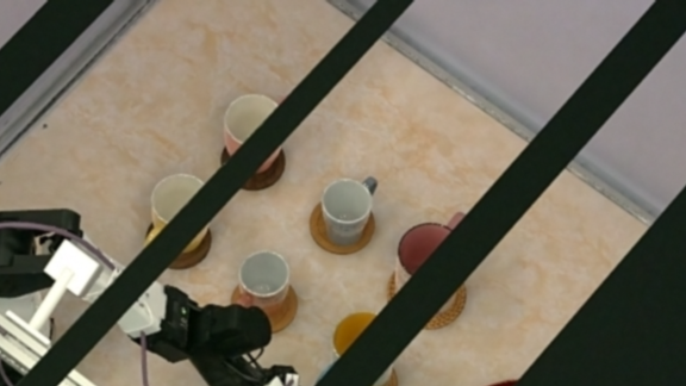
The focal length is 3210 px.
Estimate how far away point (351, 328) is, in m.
4.31
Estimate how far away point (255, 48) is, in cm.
459.4
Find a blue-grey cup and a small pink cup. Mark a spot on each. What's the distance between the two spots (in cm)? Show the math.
Blue-grey cup: at (347, 224), depth ≈ 436.5 cm
Small pink cup: at (260, 280), depth ≈ 439.8 cm
Gap across the image ≈ 14.0 cm
Depth gap = 439.8 - 436.5 = 3.3 cm
Distance = √(gap across the image² + depth gap²) = √(14.0² + 3.3²) = 14.4 cm
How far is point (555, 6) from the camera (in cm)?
429.1
